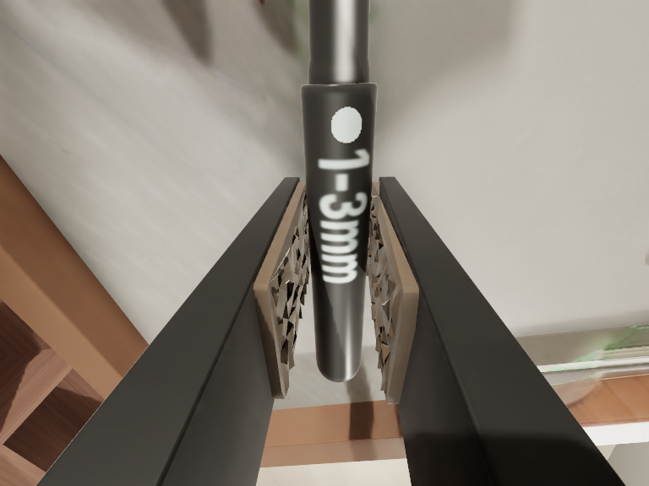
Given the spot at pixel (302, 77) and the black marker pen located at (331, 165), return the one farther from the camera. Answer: The spot at pixel (302, 77) sits farther back.
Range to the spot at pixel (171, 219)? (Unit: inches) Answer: The camera is 4.3in from the spot at pixel (171, 219).
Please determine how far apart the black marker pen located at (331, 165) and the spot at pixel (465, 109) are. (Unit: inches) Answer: Best guess: 2.2in.
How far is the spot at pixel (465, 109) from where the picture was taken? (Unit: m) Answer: 0.086m or so.
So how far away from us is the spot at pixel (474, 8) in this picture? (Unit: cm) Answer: Looks like 7.4cm.
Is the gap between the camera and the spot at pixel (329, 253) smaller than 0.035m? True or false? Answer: False.
